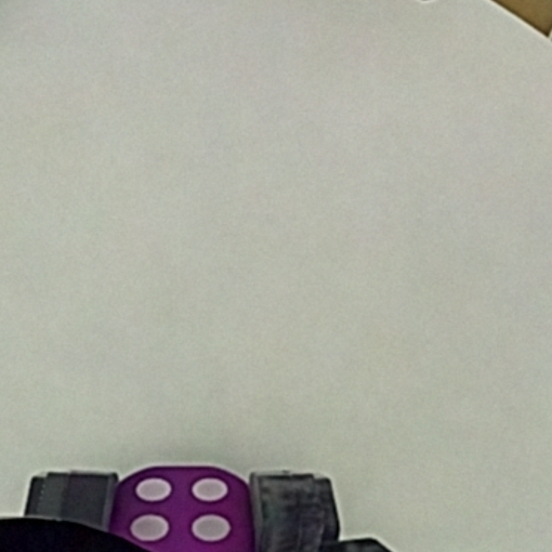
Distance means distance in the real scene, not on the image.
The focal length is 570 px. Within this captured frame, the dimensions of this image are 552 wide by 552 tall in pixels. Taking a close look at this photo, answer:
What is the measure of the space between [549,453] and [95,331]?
7.09 inches

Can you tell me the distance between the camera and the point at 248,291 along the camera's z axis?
0.693 ft

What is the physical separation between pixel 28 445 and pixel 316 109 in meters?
0.18

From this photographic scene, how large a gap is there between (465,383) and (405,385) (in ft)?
0.08

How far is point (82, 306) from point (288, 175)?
0.314 feet

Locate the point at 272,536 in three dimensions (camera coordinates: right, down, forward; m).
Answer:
(0.000, 0.059, 0.121)

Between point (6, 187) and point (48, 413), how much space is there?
0.309 feet

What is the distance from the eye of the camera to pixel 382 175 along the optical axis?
234mm

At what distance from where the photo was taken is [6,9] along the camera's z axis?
0.25 metres

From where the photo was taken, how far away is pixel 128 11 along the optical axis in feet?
0.82

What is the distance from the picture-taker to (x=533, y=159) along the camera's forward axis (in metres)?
0.25

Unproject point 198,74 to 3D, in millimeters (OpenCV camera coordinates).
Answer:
(-33, -89, 241)

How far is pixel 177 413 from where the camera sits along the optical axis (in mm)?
194

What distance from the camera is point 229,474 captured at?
0.15 metres

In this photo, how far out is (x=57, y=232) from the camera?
0.691ft

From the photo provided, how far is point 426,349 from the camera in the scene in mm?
211

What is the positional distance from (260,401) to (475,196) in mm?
125

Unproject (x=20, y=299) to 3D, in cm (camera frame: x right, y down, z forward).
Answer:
(-9.5, 1.0, 20.0)
